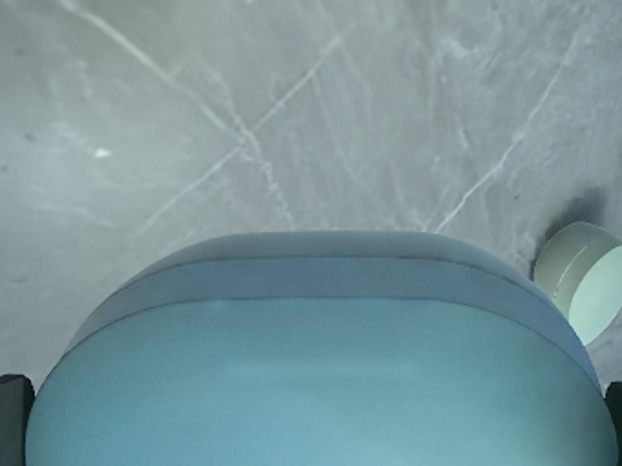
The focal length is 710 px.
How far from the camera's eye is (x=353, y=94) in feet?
0.62

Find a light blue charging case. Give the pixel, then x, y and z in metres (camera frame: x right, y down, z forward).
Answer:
[425, 344], at (0.010, 0.010, 0.064)

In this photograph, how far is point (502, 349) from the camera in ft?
0.21

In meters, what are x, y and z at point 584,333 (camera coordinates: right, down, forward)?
(0.118, 0.043, 0.302)

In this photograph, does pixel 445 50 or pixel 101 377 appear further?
pixel 445 50

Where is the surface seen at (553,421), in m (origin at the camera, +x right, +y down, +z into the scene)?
(0.023, 0.017, 0.066)

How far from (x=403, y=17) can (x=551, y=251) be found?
146 mm

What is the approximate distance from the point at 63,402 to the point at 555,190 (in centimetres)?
24.3

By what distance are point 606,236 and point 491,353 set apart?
24.4 centimetres

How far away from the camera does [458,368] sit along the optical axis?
0.212 ft

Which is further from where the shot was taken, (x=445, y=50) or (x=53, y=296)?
(x=445, y=50)

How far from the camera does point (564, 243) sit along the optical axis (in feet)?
0.94

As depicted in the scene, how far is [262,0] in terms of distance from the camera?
15.7cm

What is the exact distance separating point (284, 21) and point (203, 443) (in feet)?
0.39

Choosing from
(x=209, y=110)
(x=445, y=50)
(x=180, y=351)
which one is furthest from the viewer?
(x=445, y=50)

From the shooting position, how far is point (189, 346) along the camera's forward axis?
6.7 centimetres

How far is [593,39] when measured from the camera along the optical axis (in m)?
0.24

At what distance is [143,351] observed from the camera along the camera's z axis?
6.8cm
